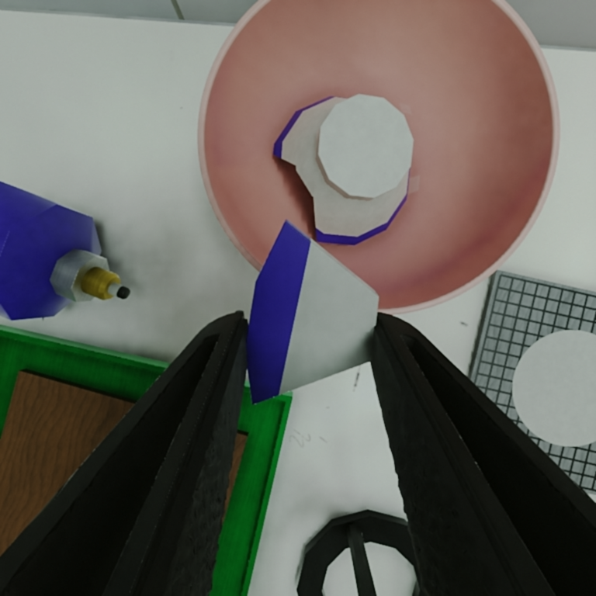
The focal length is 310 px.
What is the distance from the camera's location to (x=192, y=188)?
0.661 ft

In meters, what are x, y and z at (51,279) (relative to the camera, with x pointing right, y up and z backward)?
(-0.125, 0.009, -0.157)

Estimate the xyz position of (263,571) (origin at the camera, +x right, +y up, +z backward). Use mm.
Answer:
(-23, -181, -205)

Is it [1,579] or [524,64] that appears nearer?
[1,579]

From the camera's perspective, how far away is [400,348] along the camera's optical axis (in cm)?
6.0

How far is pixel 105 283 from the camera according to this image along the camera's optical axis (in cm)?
16.4

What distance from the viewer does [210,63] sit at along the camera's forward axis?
7.88 inches

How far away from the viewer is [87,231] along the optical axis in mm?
177

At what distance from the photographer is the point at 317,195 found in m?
0.155

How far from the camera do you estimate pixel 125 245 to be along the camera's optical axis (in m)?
0.202

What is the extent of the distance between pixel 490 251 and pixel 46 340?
25.3 cm

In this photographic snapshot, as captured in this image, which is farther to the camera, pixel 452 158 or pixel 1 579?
pixel 452 158

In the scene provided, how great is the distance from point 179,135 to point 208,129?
8.6cm

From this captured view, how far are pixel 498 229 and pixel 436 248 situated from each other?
0.031m

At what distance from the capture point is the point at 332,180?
0.140m

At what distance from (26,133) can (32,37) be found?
0.062m

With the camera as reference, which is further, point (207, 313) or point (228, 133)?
point (207, 313)
